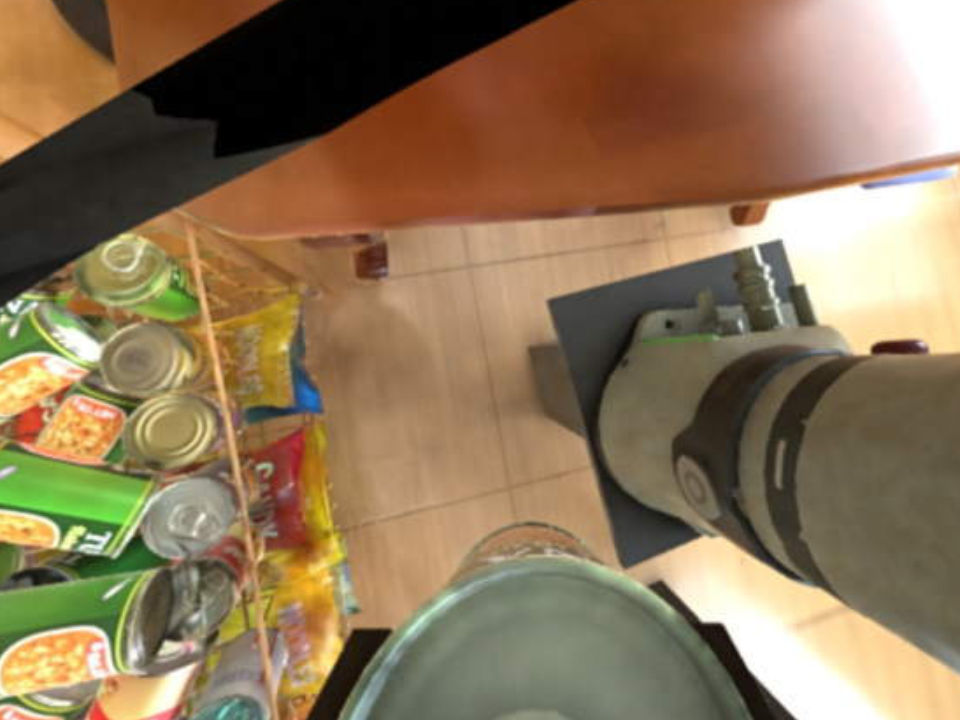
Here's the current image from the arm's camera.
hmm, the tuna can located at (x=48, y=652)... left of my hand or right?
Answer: Left!
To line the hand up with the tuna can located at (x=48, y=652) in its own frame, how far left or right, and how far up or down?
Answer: 10.3 inches left, 5.0 inches down.
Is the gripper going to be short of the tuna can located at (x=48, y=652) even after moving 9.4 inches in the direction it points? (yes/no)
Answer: No.
